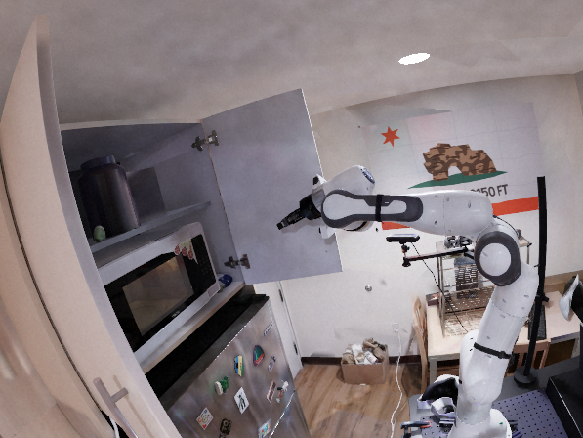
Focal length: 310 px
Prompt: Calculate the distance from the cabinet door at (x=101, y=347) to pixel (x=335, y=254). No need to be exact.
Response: 0.92 m.

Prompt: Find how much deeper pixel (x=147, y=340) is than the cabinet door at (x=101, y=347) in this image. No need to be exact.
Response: 0.43 m.

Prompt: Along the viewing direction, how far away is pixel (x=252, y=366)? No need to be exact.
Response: 1.00 m.

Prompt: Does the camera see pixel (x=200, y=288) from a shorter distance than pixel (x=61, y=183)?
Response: No.

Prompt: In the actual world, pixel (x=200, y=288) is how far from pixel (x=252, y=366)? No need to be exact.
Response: 0.33 m.

